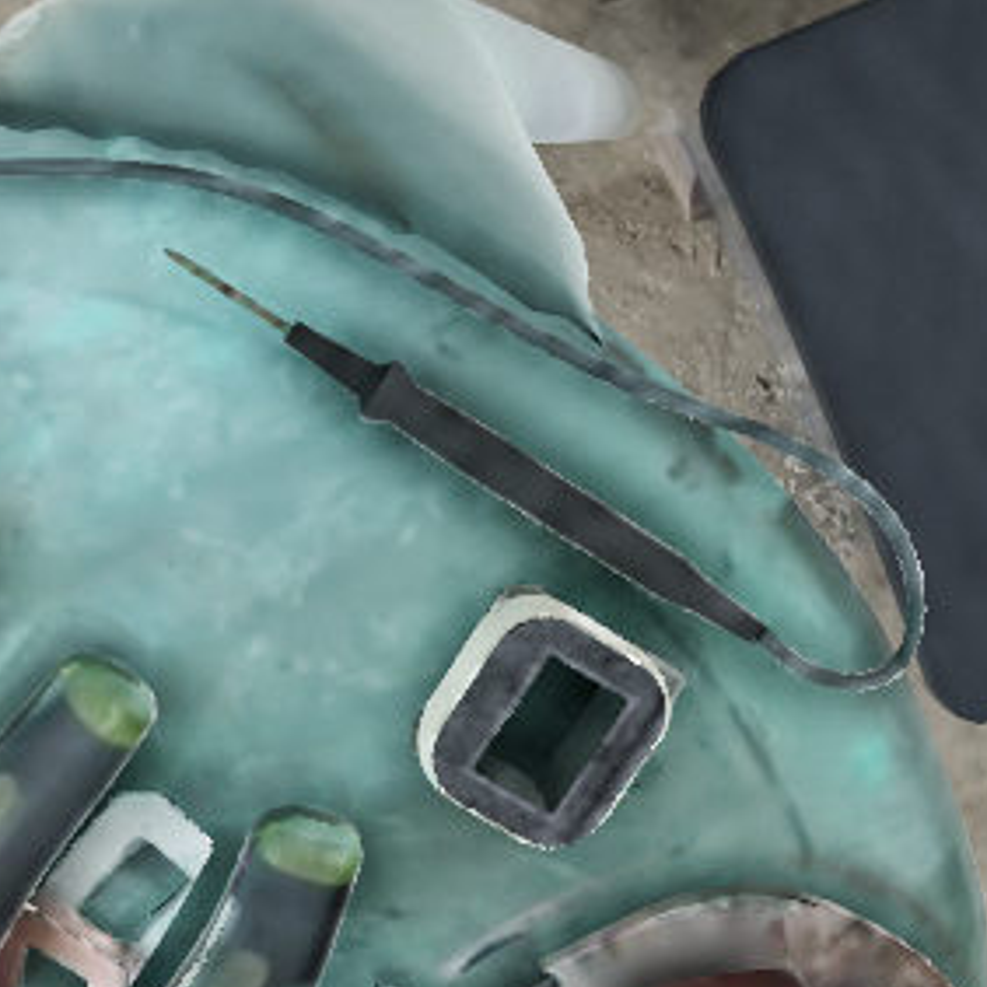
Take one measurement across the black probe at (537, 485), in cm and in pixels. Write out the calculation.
True size ≈ 10.6 cm
Opposite edges: (182, 269), (766, 624)
Size in the image = sqrt((766 - 182)^2 + (624 - 269)^2) = 683 px
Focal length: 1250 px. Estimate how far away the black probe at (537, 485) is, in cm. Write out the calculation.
Depth = focal length * true size / size in the image = 1250 * 10.6 / 683 = 19.4 cm
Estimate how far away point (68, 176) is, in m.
0.192
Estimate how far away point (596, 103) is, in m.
0.496
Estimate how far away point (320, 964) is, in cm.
17.6
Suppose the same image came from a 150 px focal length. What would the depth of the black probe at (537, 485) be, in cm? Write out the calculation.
Depth = focal length * true size / size in the image = 150 * 10.6 / 683 = 2.3 cm
